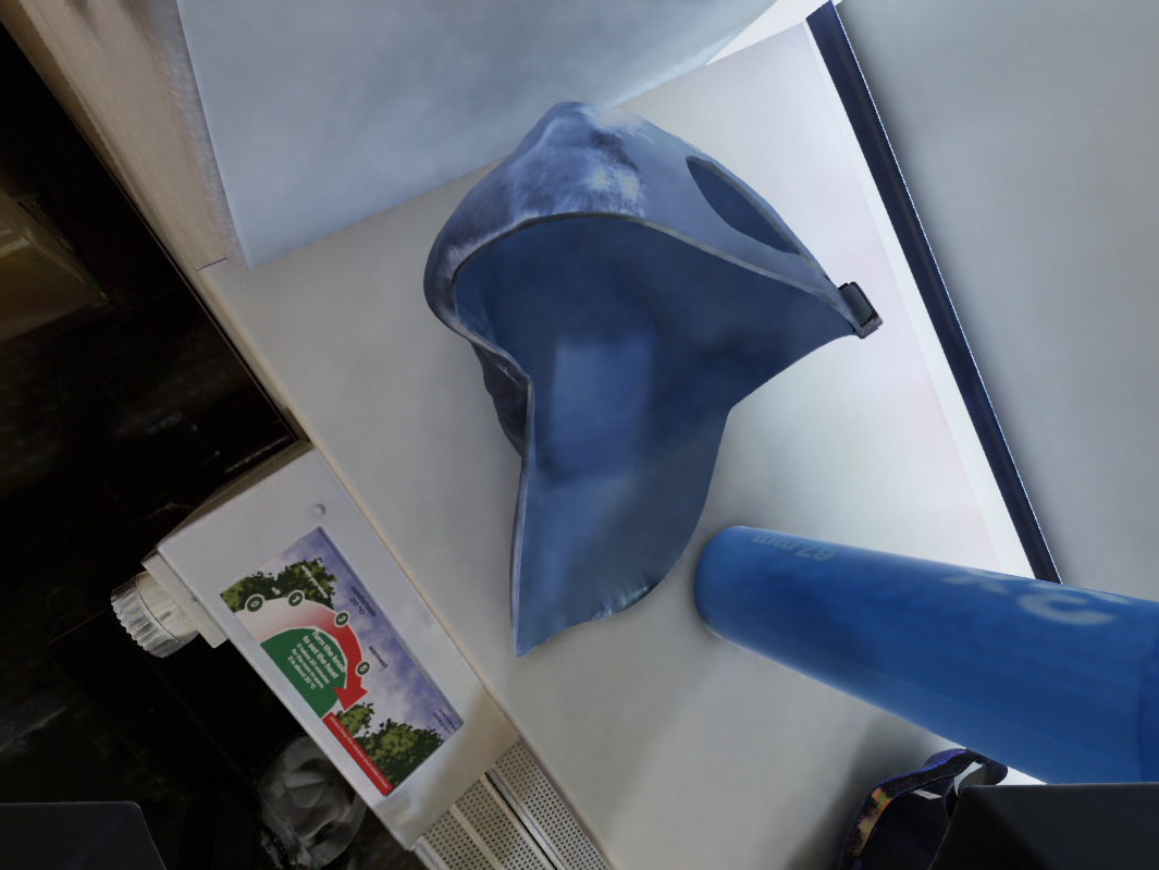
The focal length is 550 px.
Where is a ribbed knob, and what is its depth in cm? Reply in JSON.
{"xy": [152, 634], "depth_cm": 37.1}
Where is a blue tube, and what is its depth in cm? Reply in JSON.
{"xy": [1012, 690], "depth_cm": 19.5}
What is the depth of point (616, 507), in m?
0.305
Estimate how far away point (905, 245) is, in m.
0.359
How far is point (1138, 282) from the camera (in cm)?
29.3
